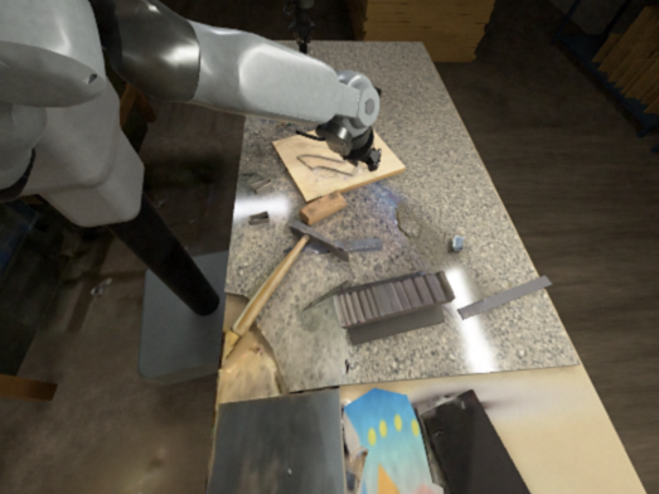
For the brown block at pixel column 329, row 201 and the hammer at pixel column 250, row 309, which is farther from the camera?
the brown block

For the ribbed block at pixel column 402, row 298 and pixel column 320, row 219, which is farther from the camera?
pixel column 320, row 219

For the long grey metal strip at pixel column 463, row 311 and pixel column 305, row 451, which is farther from the camera?
the long grey metal strip at pixel column 463, row 311

Estimate the distance between the camera and pixel column 406, row 425. Answer in mm.
about 563 millimetres

The long grey metal strip at pixel column 463, row 311 and the brown block at pixel column 329, row 201: distance in mm?
about 427 millimetres

What's the depth of pixel column 343, row 347 in this frame in mm?
about 623 millimetres

Estimate the true distance between the ribbed block at pixel column 402, row 298 and the hammer at pixel column 250, row 309. Answer in mm.
about 322 millimetres

Using depth, how far is pixel column 305, row 451 from pixel column 343, row 347 in mm?
about 196 millimetres

